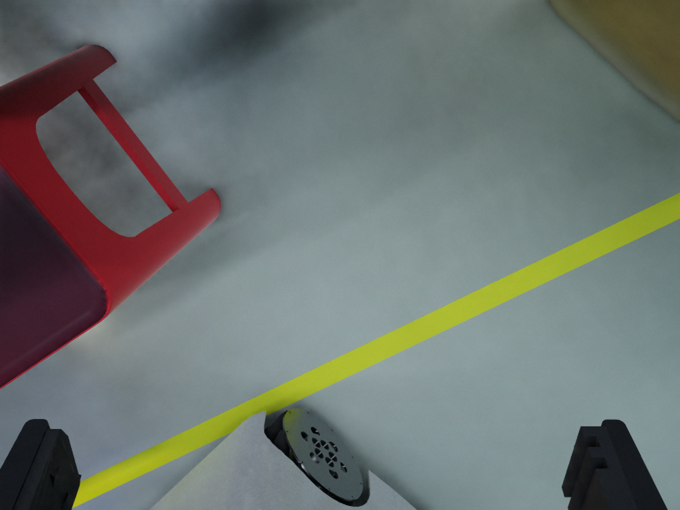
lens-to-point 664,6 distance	813 mm
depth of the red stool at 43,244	723 mm
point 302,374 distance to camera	1269 mm
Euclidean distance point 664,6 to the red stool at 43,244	744 mm
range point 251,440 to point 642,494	1094 mm
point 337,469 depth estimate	1177 mm
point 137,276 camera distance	818 mm
